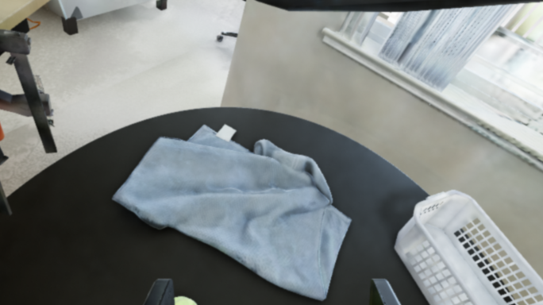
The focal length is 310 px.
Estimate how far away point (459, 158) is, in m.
1.044
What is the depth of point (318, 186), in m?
0.692
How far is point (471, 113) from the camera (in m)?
0.930
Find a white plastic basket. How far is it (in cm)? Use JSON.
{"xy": [430, 230], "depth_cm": 72.6}
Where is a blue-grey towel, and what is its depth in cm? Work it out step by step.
Pixel: (209, 204)
Edges: (146, 152), (341, 244)
Apparent size = √((341 - 146)² + (244 - 152)²) = 216 px
Actual size ≈ 43.9 cm
Depth = focal length · actual size / apparent size = 310 · 43.9 / 216 = 63.0 cm
